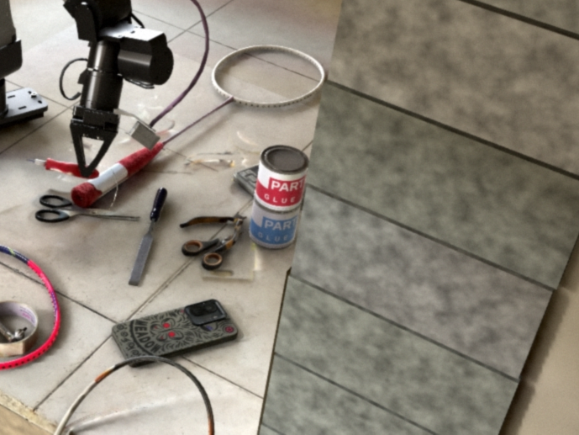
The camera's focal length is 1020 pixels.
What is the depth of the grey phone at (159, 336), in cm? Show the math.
Physical span ≈ 16.3 cm
Edge pixels: (118, 347), (230, 318)
Span in pixels = sqrt((230 - 118)^2 + (347 - 318)^2) = 116 px
Depth = focal length * physical span / span in pixels = 1020 * 16.3 / 116 = 143.3 cm
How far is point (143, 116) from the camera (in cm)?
182.2
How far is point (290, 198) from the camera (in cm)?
150.7
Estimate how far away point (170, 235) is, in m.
1.563
